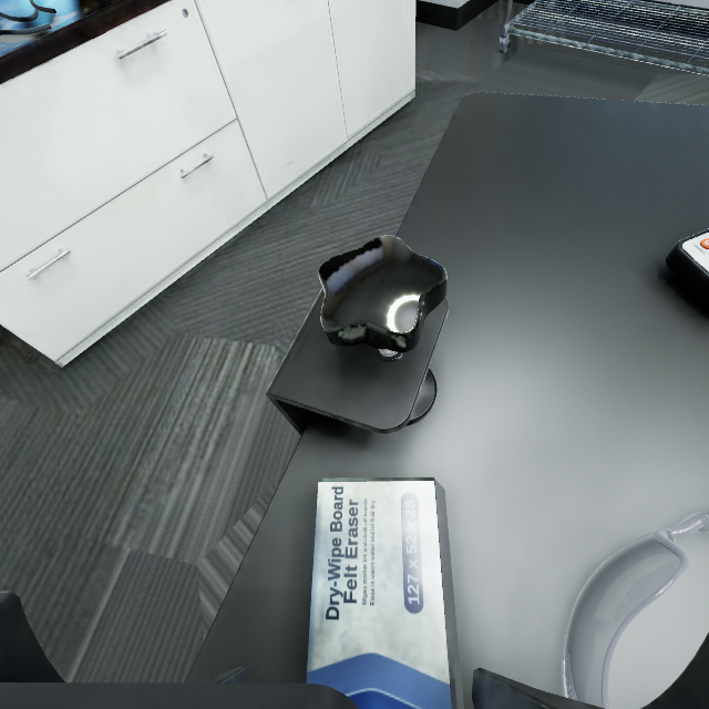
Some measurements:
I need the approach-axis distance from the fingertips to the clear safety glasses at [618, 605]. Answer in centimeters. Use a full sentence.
Only counting the approach direction, the clear safety glasses at [618, 605] is forward of the fingertip plane by 0.8 centimeters.
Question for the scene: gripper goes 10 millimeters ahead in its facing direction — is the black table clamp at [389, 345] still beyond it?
yes
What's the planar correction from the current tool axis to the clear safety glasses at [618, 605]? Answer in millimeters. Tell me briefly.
Move the gripper 86 millimeters right and 21 millimeters up.
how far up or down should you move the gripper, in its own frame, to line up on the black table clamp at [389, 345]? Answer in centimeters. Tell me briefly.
It's 10.6 centimeters up.
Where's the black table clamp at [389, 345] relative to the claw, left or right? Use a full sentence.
In the photo, the black table clamp at [389, 345] is found to the right of the gripper.
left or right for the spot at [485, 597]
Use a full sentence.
Relative to my fingers, the spot at [485, 597] is on my right.
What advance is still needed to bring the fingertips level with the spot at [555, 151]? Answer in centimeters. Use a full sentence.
Measured along the approach axis, the fingertips are short of the spot at [555, 151] by 21.6 centimeters.
